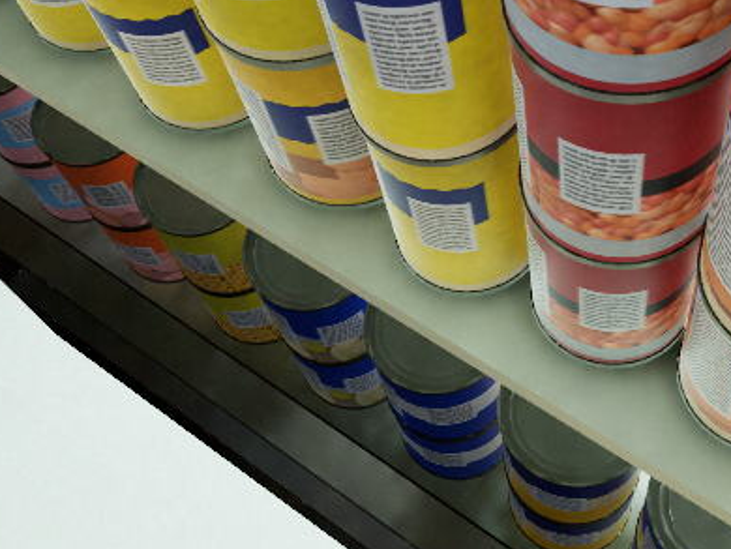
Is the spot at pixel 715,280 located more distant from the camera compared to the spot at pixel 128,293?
no
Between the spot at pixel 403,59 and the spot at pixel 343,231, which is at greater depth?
The spot at pixel 343,231 is further.
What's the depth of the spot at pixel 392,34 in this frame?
I'd say 25.8 centimeters.
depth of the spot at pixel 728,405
Roughly 33.0 centimeters.
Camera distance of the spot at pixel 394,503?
Close to 96.4 centimeters.
